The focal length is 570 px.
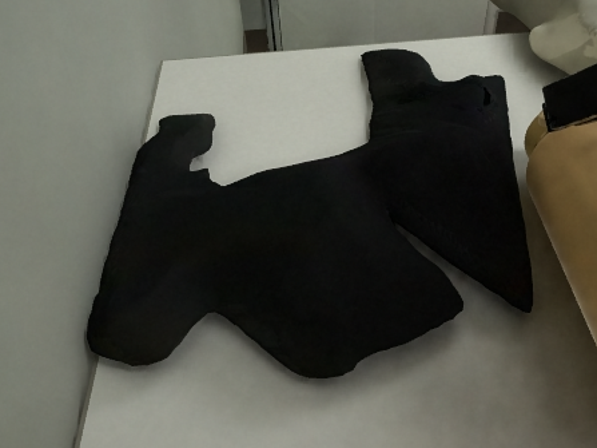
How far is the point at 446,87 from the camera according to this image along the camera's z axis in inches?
20.68

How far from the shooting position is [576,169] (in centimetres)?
38.8

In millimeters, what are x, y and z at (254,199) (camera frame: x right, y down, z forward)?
(-31, -19, 420)

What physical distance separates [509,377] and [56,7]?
0.39 m

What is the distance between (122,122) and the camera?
527 mm

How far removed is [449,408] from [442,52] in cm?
44.7

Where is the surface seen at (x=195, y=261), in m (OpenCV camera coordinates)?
(-0.069, 0.024, 0.402)

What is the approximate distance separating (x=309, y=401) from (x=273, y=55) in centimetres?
44.3

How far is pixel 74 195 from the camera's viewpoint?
15.83 inches

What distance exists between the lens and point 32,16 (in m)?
0.35

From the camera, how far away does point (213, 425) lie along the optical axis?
1.223 feet

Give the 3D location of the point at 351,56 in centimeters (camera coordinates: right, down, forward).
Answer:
(6.5, -20.3, 67.3)

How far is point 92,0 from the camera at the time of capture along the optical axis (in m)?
0.47

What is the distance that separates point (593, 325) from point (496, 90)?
0.25m

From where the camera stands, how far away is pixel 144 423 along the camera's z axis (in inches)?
14.86

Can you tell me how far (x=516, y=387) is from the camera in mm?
374
